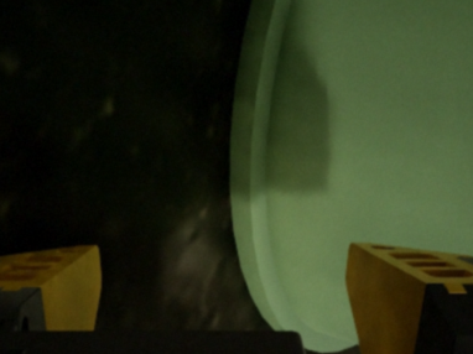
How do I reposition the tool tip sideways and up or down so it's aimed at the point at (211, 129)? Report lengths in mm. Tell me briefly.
That's 4mm left and 22mm up.

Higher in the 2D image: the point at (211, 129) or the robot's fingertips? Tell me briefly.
The point at (211, 129) is higher in the 2D image.

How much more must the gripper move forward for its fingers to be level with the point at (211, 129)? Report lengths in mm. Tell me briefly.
Looks like 60mm.

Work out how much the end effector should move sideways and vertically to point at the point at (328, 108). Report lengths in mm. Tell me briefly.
Translate 38mm right and 30mm up.

